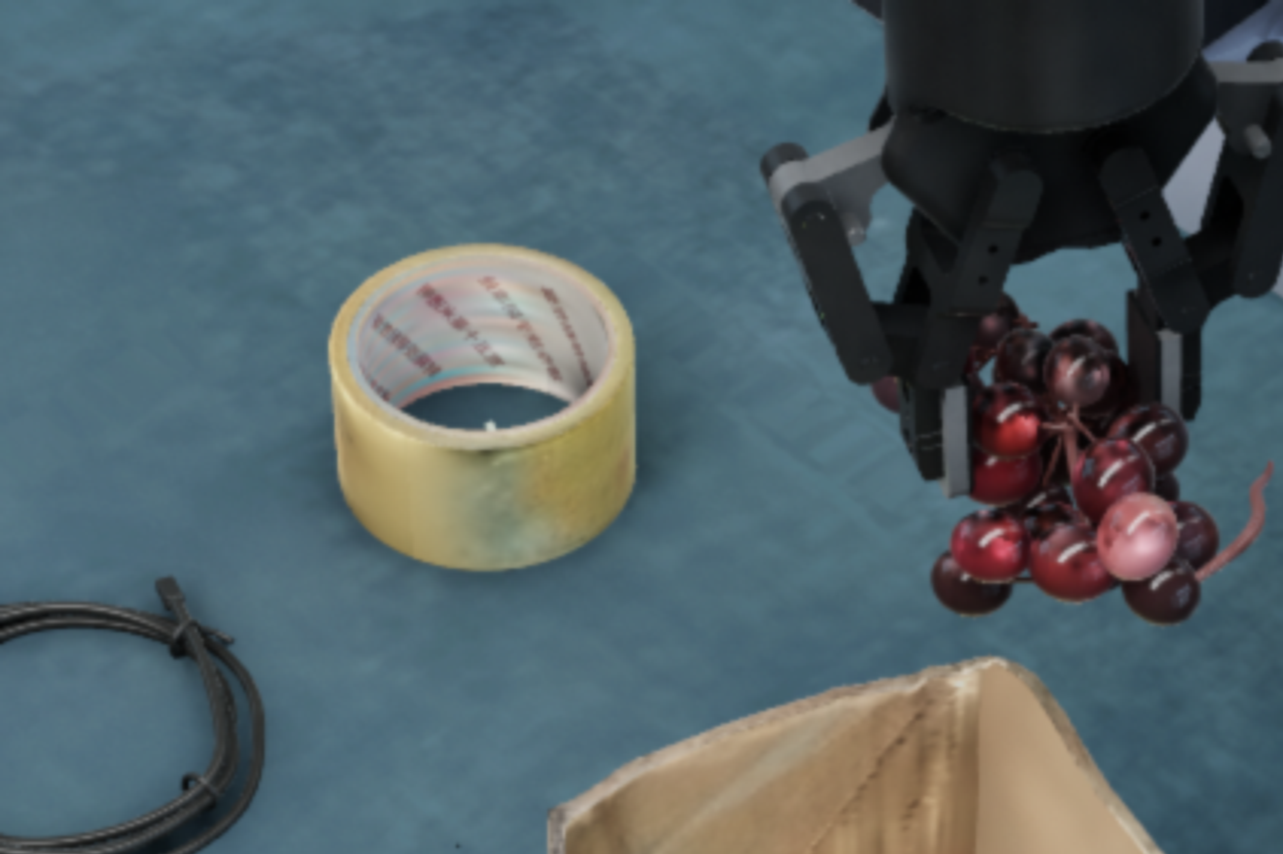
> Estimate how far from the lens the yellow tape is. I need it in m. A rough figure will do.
Close to 1.5 meters.
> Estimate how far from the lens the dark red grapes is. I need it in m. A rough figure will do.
Close to 1.2 meters.
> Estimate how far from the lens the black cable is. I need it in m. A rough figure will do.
Close to 1.4 meters.
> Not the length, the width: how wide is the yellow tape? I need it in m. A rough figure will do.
0.1 meters or so.
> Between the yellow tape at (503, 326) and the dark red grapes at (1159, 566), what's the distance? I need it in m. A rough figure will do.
About 0.4 meters, straight-line.
